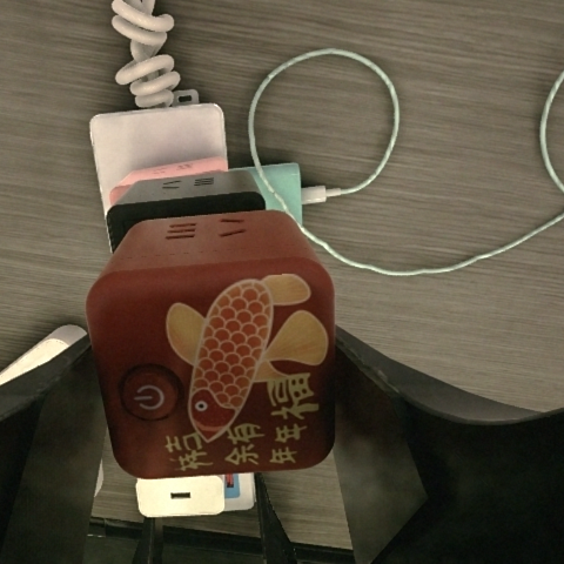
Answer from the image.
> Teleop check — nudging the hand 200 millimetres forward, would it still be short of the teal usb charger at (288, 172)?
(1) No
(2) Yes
1
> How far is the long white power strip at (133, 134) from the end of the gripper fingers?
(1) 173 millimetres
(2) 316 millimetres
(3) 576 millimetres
1
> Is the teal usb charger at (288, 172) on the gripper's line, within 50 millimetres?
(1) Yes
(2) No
2
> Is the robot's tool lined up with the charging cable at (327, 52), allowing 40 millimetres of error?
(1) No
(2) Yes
1
